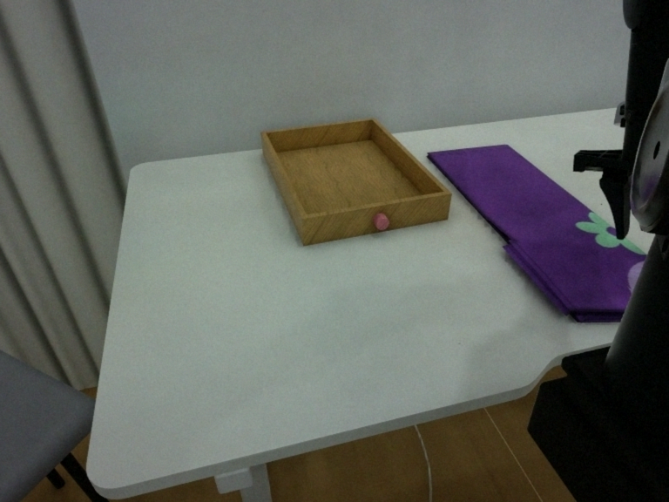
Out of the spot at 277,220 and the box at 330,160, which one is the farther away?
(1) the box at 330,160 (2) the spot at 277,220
1
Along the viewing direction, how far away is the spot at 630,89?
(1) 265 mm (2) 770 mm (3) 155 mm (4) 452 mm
4
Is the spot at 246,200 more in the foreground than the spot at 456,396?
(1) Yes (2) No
2
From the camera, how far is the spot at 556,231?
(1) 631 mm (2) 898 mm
1
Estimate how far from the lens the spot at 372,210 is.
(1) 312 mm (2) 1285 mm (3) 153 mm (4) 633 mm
4
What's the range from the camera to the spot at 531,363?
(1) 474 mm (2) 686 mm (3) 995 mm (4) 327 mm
1
